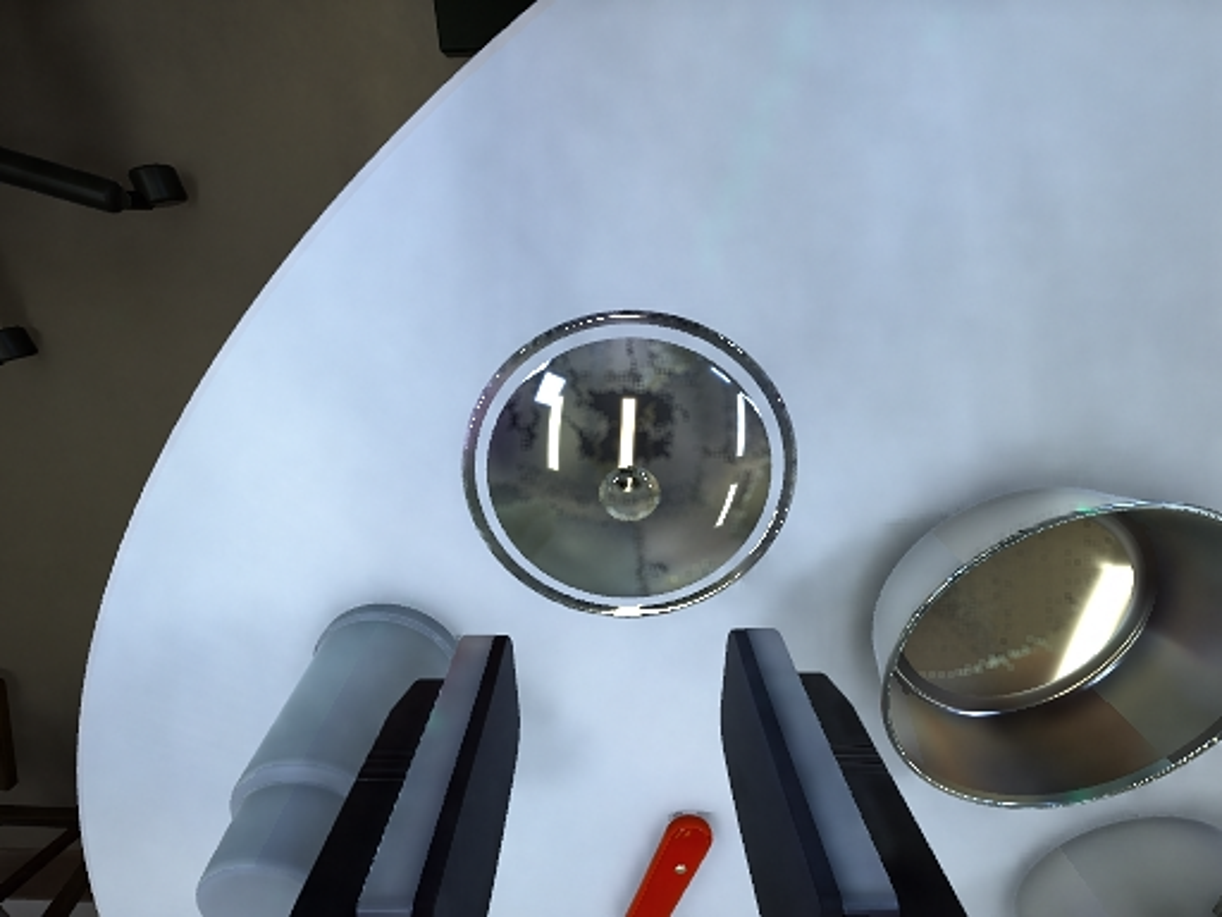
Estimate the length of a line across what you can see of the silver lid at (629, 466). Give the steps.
True size ~ 7.7 cm
Edges: (486, 466), (770, 466)
Size in pixels = 770 - 486 = 284 px
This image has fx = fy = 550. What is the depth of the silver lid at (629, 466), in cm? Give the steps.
Depth = focal length * true size / size in pixels = 550 * 7.7 / 284 = 14.9 cm
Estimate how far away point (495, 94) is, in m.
0.118
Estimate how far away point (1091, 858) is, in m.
0.197
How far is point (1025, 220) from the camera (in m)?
0.127
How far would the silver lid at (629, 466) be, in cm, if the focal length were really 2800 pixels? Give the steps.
Depth = focal length * true size / size in pixels = 2800 * 7.7 / 284 = 75.9 cm
